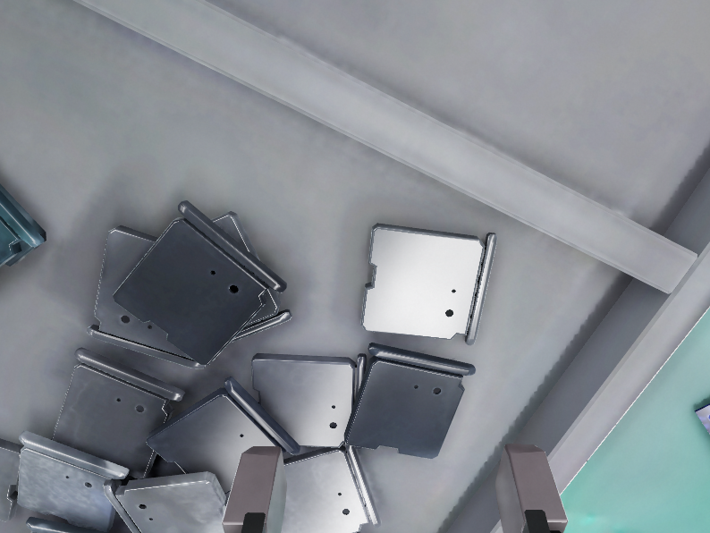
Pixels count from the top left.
### Grasp planning: width of the notched square plate at (412, 302), in centimetres? Digits only.
3.9

### Estimate the distance from the camera to the notched square plate at (412, 302). Give it in centimetres. Digits only.
18.0

